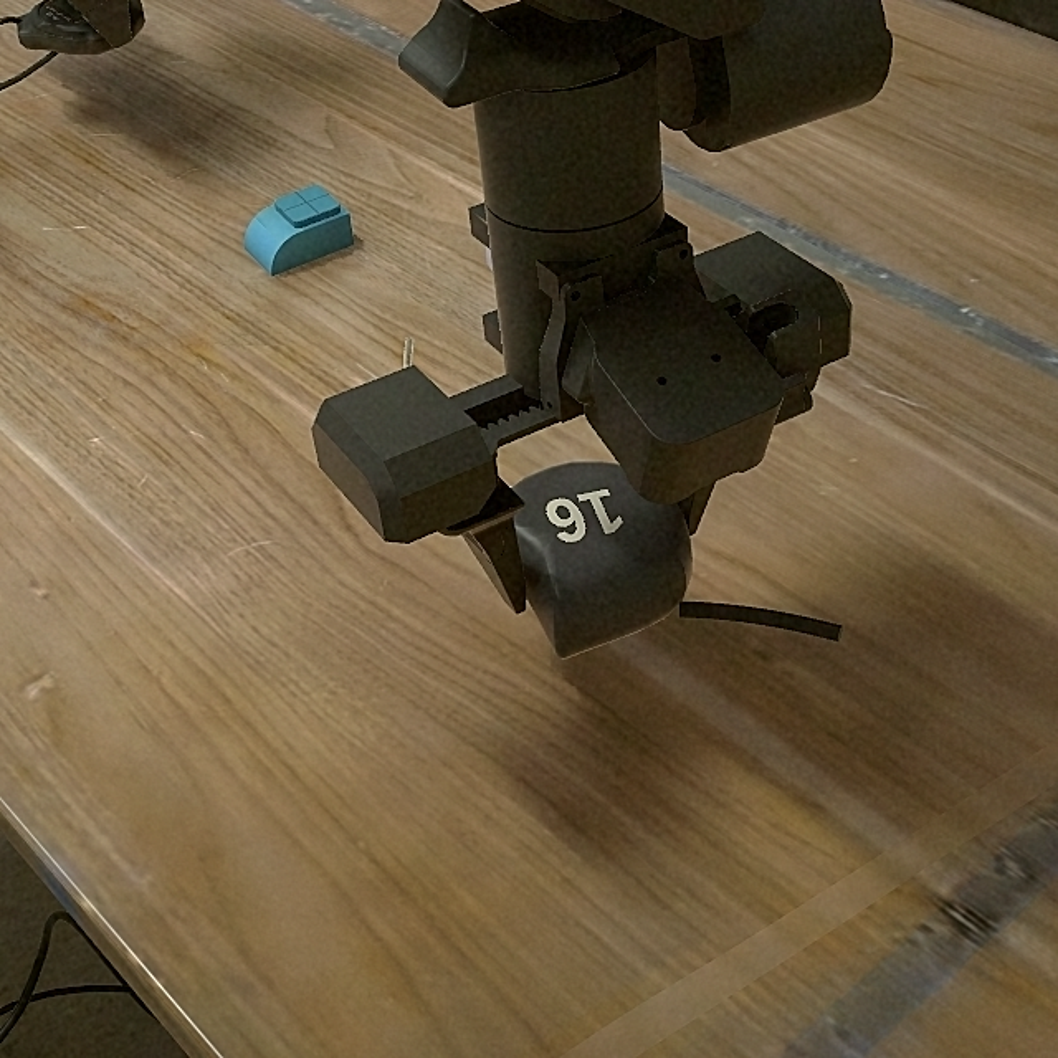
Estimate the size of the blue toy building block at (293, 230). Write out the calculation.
Real span ≈ 5.7 cm
Edges: (244, 249), (345, 210)
Apparent span = √((345 − 244)² + (249 − 210)²) = 108 px
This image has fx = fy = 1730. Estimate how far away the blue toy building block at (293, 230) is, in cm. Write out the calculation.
Depth = focal length × real span ÷ apparent span = 1730 × 5.7 ÷ 108 = 91.3 cm
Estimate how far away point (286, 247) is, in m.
0.869
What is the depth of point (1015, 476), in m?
0.732
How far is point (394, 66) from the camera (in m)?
1.033
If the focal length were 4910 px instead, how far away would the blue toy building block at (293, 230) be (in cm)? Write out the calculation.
Depth = focal length × real span ÷ apparent span = 4910 × 5.7 ÷ 108 = 259.1 cm
